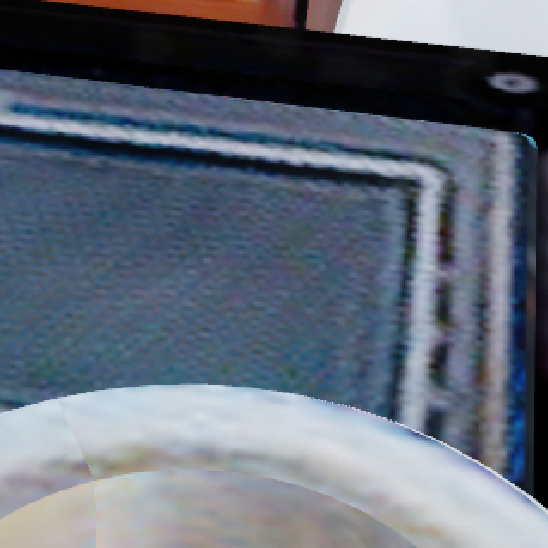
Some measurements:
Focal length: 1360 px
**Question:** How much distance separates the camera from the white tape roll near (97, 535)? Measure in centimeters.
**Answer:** 10.0 cm

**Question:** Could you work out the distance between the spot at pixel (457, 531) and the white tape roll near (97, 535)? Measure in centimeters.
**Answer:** 2.6 cm

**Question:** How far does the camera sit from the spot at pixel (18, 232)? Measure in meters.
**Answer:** 0.221 m

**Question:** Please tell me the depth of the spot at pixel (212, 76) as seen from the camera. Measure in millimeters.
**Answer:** 259 mm

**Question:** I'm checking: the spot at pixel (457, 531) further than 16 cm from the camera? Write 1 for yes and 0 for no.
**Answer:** 0

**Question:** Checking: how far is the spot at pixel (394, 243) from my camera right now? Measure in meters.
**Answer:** 0.225 m

